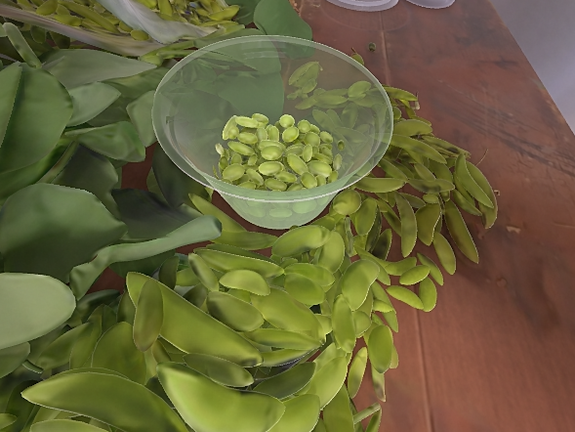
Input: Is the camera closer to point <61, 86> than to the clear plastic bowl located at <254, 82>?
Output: Yes
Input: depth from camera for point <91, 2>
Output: Approx. 8.3 inches
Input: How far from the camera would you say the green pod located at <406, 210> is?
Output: Approx. 5.9 inches
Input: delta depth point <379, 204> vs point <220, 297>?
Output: Approx. 2.9 inches
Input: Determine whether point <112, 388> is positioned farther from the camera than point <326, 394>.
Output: No
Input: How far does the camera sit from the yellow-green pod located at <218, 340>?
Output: Approx. 3.4 inches
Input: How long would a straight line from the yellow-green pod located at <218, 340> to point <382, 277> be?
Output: Approx. 3.8 inches
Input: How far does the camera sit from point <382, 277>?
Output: Approx. 5.6 inches
